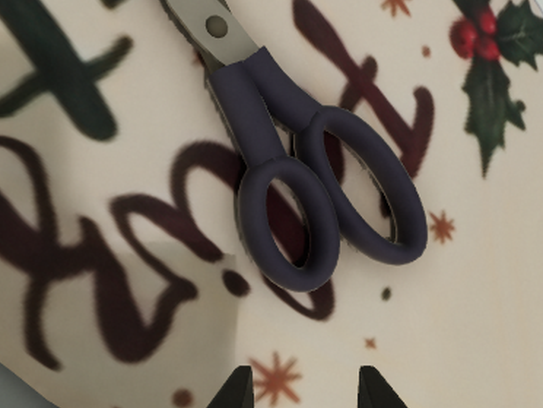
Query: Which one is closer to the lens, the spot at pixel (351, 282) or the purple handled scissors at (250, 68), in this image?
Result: purple handled scissors at (250, 68)
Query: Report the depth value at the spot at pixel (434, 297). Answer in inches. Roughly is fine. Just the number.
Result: 9
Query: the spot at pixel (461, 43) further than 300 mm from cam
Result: no
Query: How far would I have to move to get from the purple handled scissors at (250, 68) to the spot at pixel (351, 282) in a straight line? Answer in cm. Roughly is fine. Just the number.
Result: 9
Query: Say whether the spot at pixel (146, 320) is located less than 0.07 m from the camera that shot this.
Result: no
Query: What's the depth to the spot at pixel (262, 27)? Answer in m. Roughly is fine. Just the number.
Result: 0.20
